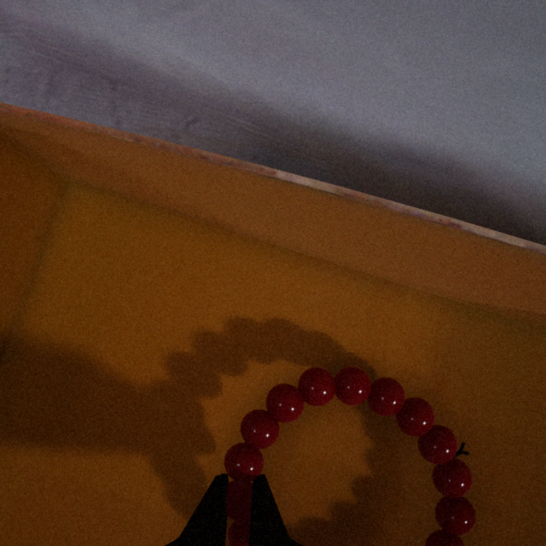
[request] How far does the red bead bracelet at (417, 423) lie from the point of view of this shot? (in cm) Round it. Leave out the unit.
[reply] 16
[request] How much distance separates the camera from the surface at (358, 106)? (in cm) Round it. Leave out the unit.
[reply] 19
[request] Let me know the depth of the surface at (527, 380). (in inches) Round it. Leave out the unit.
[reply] 7
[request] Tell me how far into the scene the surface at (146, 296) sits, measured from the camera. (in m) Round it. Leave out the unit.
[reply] 0.18
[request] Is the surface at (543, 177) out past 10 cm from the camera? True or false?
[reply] true
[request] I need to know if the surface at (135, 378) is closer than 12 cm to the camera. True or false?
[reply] false
